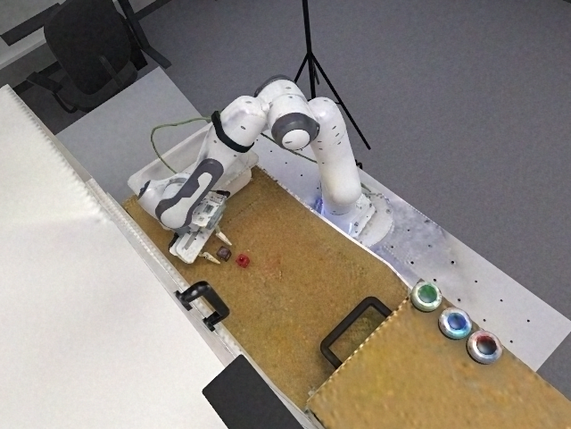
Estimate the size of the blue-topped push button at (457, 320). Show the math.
Physical size: about 7.7 cm
Edge pixels: (443, 335), (466, 311)
Size in the image = sqrt((466 - 443)^2 + (335 - 311)^2) = 33 px
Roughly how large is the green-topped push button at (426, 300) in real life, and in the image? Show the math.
Physical size: about 7.4 cm
Edge pixels: (426, 281), (426, 312)
Size in the image = 312 - 281 = 31 px
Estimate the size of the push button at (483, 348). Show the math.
Physical size: about 7.4 cm
Edge pixels: (472, 359), (496, 336)
Size in the image = sqrt((496 - 472)^2 + (359 - 336)^2) = 33 px
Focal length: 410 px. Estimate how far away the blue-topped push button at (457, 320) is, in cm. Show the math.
Depth = focal length * physical size / size in the image = 410 * 7.7 / 33 = 95.7 cm
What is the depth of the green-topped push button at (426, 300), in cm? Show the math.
Depth = focal length * physical size / size in the image = 410 * 7.4 / 31 = 97.9 cm
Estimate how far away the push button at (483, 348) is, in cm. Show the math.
Depth = focal length * physical size / size in the image = 410 * 7.4 / 33 = 91.9 cm
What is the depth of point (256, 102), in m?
1.010
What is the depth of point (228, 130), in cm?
101.1
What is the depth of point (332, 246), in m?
1.372
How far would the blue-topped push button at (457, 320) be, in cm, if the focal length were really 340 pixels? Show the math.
Depth = focal length * physical size / size in the image = 340 * 7.7 / 33 = 79.3 cm
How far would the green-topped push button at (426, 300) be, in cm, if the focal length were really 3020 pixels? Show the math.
Depth = focal length * physical size / size in the image = 3020 * 7.4 / 31 = 720.9 cm
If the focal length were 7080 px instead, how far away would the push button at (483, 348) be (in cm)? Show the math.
Depth = focal length * physical size / size in the image = 7080 * 7.4 / 33 = 1587.6 cm
